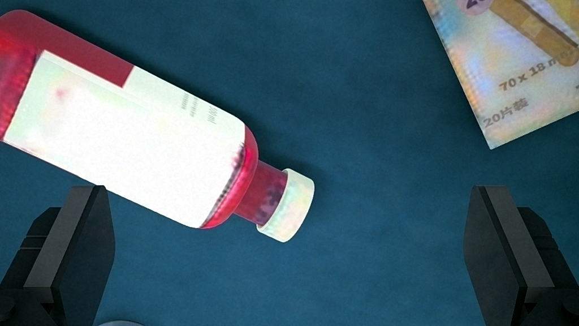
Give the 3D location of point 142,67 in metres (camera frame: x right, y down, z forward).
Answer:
(-0.082, -0.054, 0.387)

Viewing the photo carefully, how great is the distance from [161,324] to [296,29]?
0.227 meters

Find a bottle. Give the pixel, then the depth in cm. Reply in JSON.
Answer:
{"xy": [168, 144], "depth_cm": 34.7}

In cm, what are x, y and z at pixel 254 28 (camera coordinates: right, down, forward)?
(-1.9, -7.3, 37.5)

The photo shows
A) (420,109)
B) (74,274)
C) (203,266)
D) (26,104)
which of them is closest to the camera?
(74,274)

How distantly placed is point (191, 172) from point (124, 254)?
0.400ft

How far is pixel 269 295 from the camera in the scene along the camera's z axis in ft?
1.512

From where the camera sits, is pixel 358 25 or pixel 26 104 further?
pixel 358 25

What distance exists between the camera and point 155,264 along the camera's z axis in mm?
450

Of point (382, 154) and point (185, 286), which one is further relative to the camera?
point (185, 286)

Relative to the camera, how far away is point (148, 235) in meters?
0.440

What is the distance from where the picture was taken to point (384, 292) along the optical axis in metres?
0.458

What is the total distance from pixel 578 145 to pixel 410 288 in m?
0.139

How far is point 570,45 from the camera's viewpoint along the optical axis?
1.170 ft

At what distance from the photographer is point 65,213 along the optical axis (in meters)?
0.147

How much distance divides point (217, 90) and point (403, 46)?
4.21 inches

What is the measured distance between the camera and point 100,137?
1.125 ft

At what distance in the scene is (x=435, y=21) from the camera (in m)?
0.352
